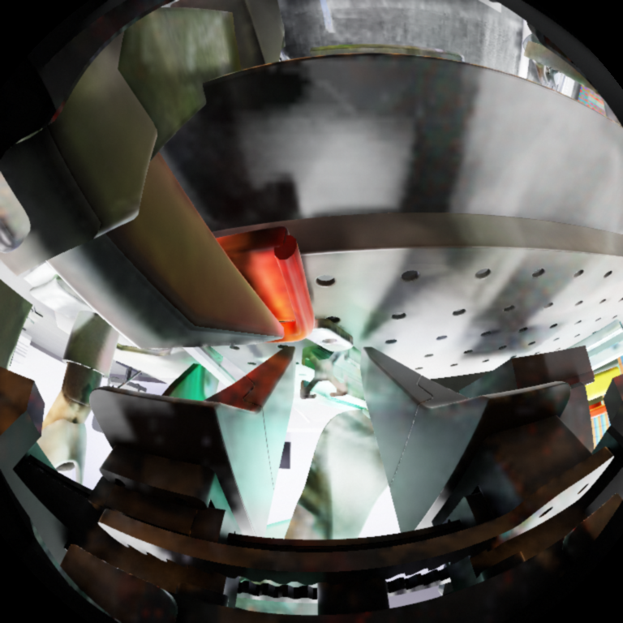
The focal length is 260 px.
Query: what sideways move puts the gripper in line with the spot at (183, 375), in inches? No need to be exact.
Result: About 4 in to the left, I think.
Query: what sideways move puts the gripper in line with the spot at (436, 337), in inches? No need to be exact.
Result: About 2 in to the right, I think.
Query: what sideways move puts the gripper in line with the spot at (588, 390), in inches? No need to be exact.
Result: About 12 in to the right, I think.
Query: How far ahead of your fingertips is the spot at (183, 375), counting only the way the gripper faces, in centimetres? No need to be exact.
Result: About 4 cm, forward only.
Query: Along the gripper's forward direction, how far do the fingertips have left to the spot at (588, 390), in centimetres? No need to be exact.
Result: Something like 3 cm.
